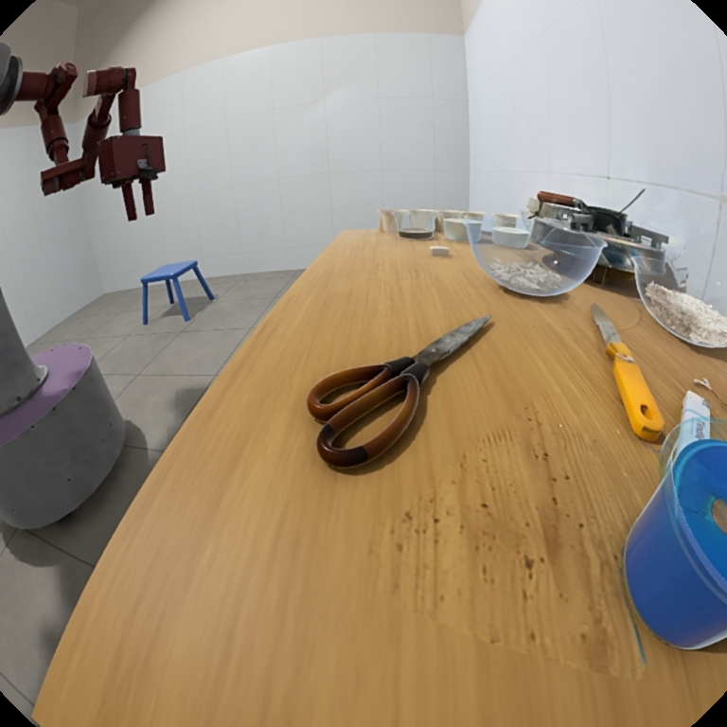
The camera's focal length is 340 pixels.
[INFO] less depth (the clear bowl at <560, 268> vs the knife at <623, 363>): knife
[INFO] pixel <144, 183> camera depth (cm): 52.2
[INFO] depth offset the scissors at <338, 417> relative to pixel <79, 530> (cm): -38.1
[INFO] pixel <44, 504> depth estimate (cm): 49.7
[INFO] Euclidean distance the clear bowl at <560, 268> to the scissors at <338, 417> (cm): 28.4
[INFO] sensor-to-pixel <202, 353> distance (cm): 132.6
